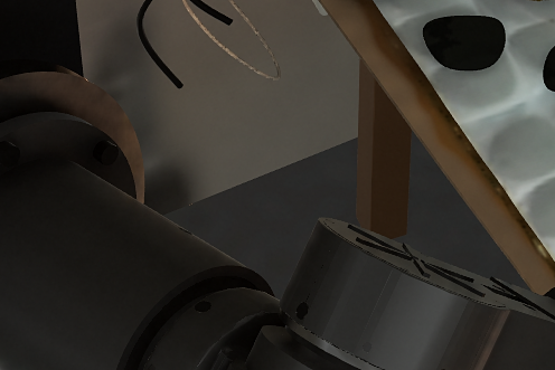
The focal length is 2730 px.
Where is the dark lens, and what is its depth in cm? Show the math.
Pixel: (481, 37)
Edge pixels: (425, 43), (505, 43)
Size in the image = 505 − 425 = 80 px
Actual size ≈ 5.4 cm
Distance from the camera = focal length × actual size / size in the image = 2730 × 5.4 / 80 = 184.3 cm
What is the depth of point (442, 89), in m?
1.80
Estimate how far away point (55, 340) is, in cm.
111.6
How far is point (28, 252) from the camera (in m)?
1.14
